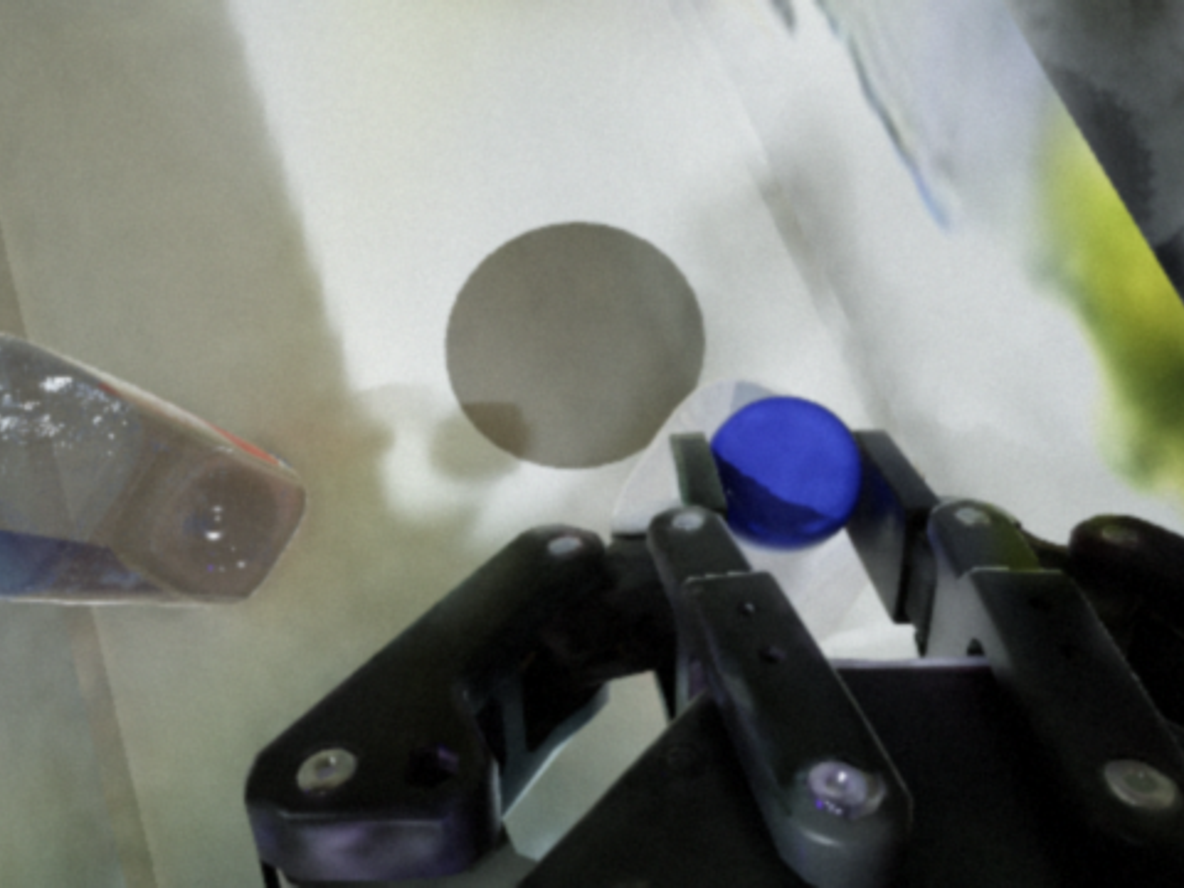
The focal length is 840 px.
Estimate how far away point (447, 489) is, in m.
0.34
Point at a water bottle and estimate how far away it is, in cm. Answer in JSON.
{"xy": [33, 425], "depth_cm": 20.3}
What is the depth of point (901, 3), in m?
0.23
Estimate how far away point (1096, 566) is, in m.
0.12
